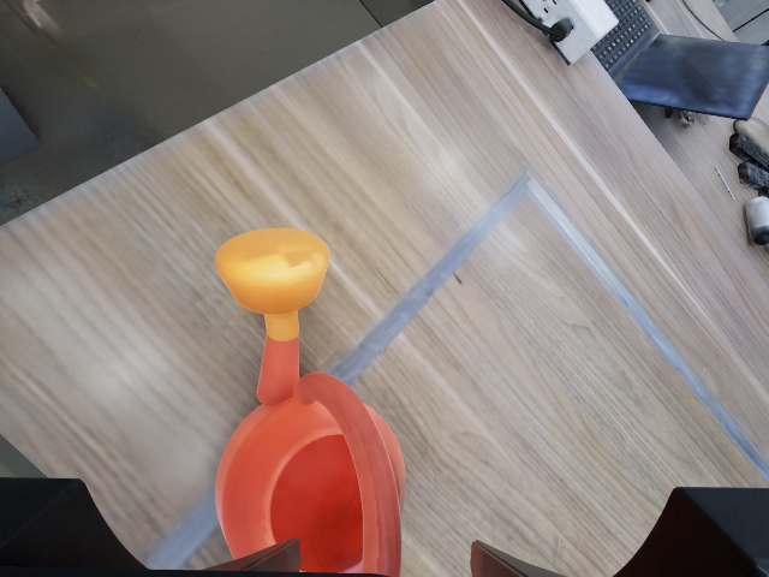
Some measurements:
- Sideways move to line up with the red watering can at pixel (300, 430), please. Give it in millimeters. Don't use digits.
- left by forty-five millimetres
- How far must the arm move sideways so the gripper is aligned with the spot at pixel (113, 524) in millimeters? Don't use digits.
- left by one hundred fifty-eight millimetres
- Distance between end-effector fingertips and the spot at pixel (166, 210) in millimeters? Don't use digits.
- two hundred fifty-three millimetres
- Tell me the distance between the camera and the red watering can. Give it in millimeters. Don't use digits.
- one hundred ninety-eight millimetres
